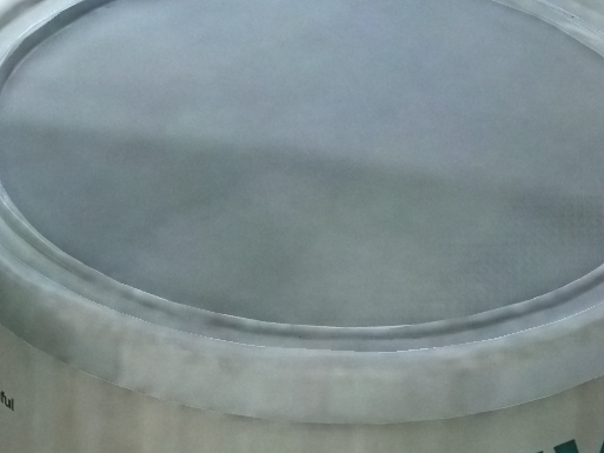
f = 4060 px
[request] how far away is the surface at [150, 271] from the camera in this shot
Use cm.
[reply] About 47.7 centimeters.
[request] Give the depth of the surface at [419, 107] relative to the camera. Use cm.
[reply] About 51.0 centimeters.
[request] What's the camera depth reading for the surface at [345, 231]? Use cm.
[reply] About 48.6 centimeters.
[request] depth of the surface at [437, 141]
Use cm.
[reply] About 50.4 centimeters.
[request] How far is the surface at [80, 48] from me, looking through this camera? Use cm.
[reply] About 51.9 centimeters.
